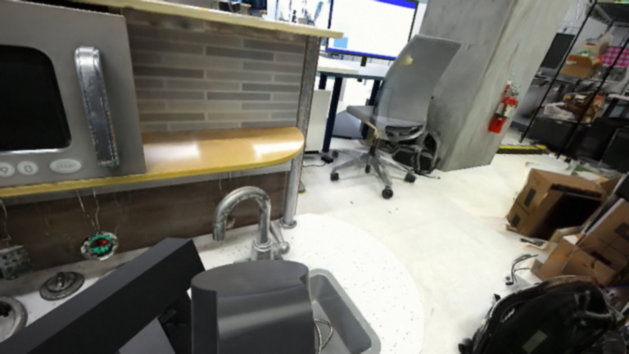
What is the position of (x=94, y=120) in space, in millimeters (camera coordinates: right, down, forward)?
(-197, -51, 257)

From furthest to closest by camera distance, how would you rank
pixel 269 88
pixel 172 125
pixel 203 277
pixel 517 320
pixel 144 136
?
pixel 517 320 → pixel 269 88 → pixel 172 125 → pixel 144 136 → pixel 203 277

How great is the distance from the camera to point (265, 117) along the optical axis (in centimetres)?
51.9

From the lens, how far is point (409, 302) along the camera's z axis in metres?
0.535

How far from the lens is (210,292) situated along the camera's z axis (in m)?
0.119

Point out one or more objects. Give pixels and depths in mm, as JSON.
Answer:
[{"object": "desk chair", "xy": [421, 51], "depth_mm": 1763}, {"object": "hob knob", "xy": [62, 282], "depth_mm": 444}, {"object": "hanging perforated slab", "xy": [20, 260], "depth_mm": 399}, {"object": "tap lever", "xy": [274, 228], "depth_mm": 569}, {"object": "tap spout", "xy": [218, 229], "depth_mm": 420}]

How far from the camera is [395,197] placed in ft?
6.660

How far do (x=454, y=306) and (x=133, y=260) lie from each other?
1416mm

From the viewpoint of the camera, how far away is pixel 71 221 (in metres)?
0.465

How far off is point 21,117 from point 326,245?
1.706 ft

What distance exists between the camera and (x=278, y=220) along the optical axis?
686mm

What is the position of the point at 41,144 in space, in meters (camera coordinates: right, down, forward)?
(-0.265, -0.031, 0.278)

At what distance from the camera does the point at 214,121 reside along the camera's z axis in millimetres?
477

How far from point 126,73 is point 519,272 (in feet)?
6.209

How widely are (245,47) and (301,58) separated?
101 mm

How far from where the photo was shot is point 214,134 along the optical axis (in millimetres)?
464

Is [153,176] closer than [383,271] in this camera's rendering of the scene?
Yes

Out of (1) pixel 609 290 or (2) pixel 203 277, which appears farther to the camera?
(1) pixel 609 290
